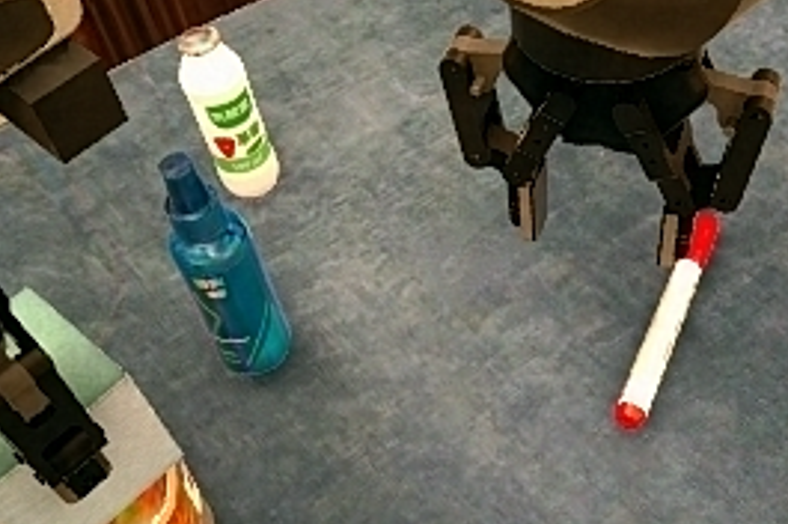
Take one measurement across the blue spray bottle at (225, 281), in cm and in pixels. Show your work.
Actual size ≈ 4.0 cm
Opposite edges: (190, 296), (264, 265)
Apparent size = √((264 - 190)² + (296 - 265)²) = 80 px
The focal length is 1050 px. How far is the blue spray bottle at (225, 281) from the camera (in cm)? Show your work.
Depth = focal length · actual size / apparent size = 1050 · 4.0 / 80 = 52.5 cm
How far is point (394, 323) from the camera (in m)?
0.604
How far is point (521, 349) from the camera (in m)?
0.586
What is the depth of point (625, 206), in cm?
64.3
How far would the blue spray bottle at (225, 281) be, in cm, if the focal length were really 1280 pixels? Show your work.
Depth = focal length · actual size / apparent size = 1280 · 4.0 / 80 = 64.0 cm
